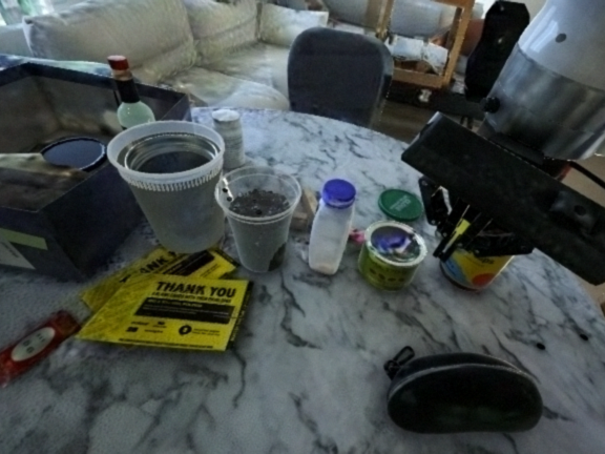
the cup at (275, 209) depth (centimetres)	34.0
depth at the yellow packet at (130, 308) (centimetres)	36.6
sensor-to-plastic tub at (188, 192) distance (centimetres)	34.8
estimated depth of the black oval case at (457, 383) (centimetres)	26.2
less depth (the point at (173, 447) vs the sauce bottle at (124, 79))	point at (173, 447)
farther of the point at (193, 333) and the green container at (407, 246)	green container at (407, 246)
